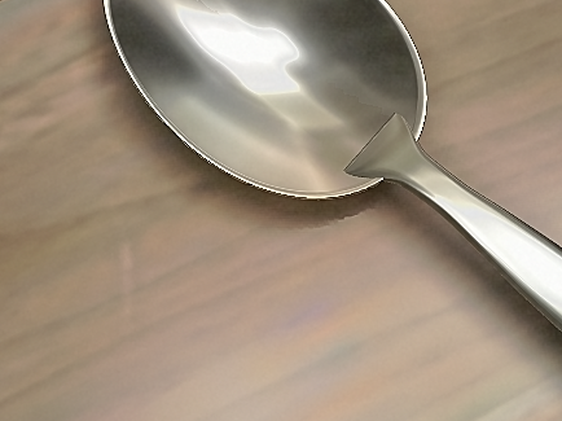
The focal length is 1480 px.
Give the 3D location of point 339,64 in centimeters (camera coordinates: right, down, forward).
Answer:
(1.1, -2.7, 27.0)

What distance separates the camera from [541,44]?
0.278 m

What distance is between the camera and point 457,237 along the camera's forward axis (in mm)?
266

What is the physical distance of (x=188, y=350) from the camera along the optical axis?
255 millimetres

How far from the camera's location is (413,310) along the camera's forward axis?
0.261 metres

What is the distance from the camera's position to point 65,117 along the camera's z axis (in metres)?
0.266

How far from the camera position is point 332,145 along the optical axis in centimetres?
26.4

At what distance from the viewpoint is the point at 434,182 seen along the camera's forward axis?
0.838 ft

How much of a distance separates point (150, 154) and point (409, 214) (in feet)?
0.156

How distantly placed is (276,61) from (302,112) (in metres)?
0.011

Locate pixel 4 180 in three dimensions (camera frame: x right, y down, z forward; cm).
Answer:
(-4.9, -0.5, 26.2)

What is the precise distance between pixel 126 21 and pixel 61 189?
32 millimetres

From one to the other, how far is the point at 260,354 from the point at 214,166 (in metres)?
0.035

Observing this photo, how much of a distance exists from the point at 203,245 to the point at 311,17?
0.154 feet

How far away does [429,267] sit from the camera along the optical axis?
263 millimetres

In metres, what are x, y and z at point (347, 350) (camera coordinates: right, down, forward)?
(0.012, 0.024, 0.258)

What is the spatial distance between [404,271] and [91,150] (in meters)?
0.060

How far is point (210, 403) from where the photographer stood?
253mm
